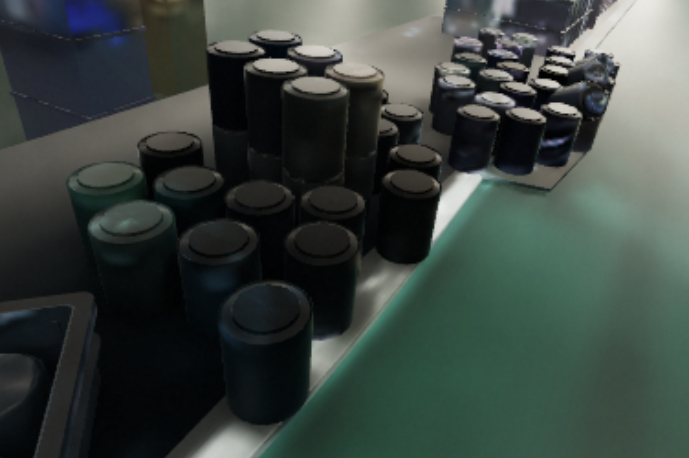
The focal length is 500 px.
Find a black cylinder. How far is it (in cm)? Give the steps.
Location: (272, 385)
Opposite edges: (265, 280), (265, 425)
Size in the image = 425 - 280 = 145 px
Real size ≈ 9.8 cm
Distance from the camera = focal length × real size / size in the image = 500 × 9.8 / 145 = 33.8 cm
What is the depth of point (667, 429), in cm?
39.9
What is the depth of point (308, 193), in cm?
46.2
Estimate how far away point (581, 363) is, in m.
0.448
